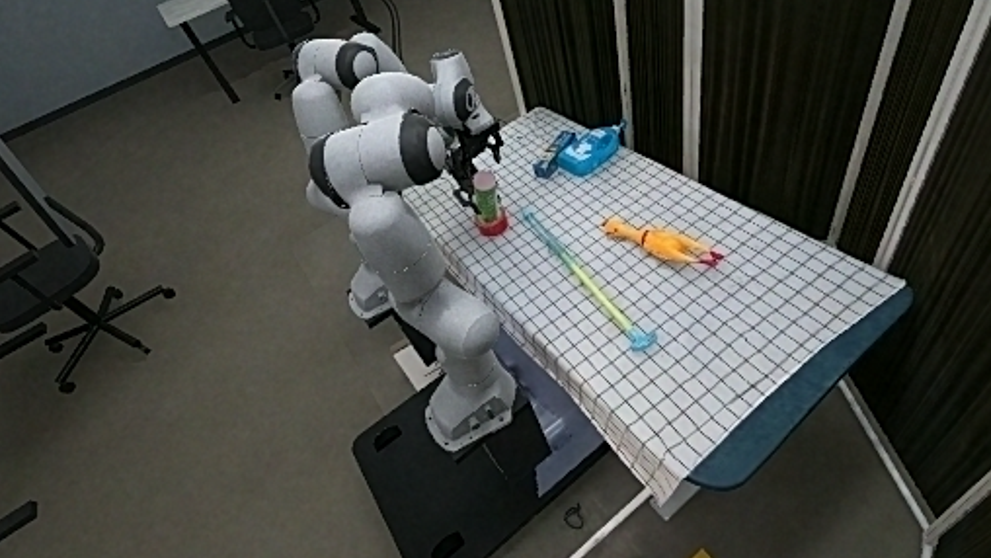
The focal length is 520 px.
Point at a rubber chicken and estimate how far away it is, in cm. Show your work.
Pixel: (662, 239)
Edge pixels: (604, 222), (717, 263)
Span in the image = √((717 − 604)² + (263 − 222)²) = 120 px
Real span ≈ 33.5 cm
Depth = focal length × real span / span in the image = 520 × 33.5 / 120 = 145.2 cm
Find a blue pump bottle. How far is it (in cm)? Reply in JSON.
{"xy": [582, 164], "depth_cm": 168.3}
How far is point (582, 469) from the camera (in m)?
1.617
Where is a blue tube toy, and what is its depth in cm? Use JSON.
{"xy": [633, 332], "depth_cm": 124.9}
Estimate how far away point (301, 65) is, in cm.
118.2
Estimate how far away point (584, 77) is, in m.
2.203
